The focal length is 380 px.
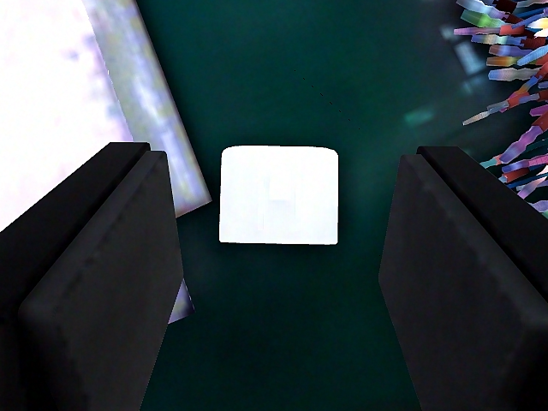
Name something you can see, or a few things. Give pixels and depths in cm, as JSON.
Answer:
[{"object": "white plastic block", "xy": [292, 190], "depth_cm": 8.9}]

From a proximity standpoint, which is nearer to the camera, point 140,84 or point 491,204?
point 491,204

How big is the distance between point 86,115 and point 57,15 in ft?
0.086

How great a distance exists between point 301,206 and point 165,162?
37mm

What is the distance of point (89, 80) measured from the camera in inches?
3.61

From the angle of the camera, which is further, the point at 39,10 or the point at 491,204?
the point at 39,10

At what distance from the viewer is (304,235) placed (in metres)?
0.088

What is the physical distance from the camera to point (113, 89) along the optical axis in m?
0.092

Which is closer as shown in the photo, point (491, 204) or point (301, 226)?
point (491, 204)

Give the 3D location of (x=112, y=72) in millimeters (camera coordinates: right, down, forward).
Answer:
(-42, -34, 98)

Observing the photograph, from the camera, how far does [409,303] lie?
5.7cm

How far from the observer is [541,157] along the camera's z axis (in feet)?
0.315

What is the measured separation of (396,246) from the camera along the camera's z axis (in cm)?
6.4

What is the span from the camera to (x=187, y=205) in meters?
0.100

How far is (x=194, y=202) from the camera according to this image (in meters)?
0.101

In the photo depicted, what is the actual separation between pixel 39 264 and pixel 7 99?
77 millimetres

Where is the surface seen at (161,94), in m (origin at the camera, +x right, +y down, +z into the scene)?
(-0.031, -0.031, 0.105)
